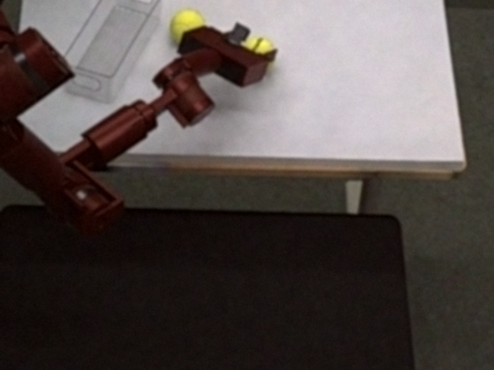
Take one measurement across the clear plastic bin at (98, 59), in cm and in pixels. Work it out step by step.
Real span ≈ 11.6 cm
Edges: (85, 23), (139, 55)
Span in pixels = √((139 − 85)² + (55 − 23)²) = 63 px
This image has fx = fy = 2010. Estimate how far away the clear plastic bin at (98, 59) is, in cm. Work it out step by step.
Distance = focal length × real span / span in pixels = 2010 × 11.6 / 63 = 370.1 cm
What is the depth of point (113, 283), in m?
3.493
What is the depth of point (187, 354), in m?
3.394
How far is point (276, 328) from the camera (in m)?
3.454
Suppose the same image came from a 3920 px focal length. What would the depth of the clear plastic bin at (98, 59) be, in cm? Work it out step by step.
Distance = focal length × real span / span in pixels = 3920 × 11.6 / 63 = 721.8 cm
